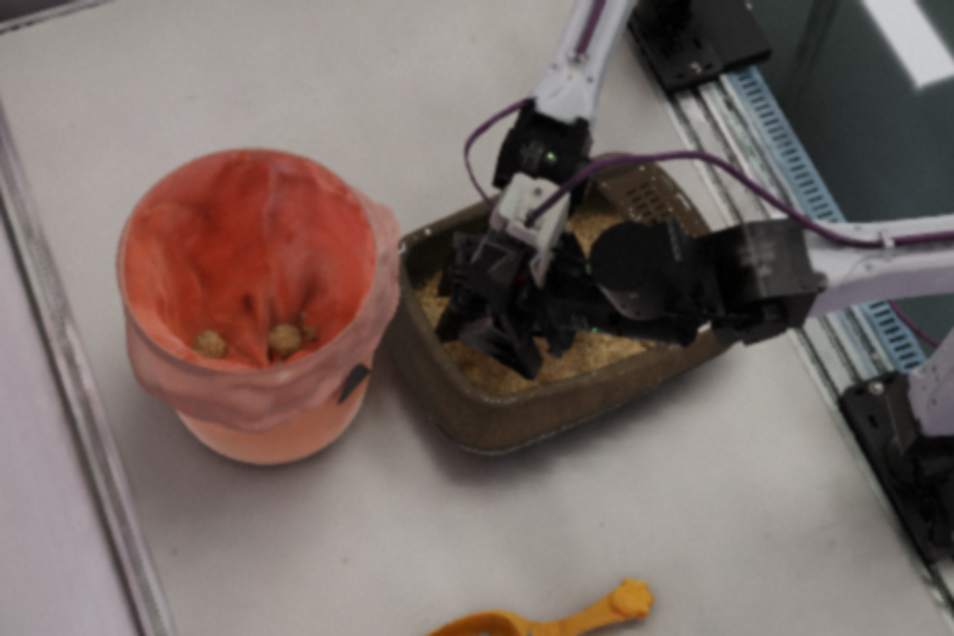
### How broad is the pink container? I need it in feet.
Approx. 0.8 ft.

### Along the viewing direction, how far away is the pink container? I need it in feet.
Approx. 5.0 ft.

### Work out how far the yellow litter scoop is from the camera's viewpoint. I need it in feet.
Approx. 5.0 ft.

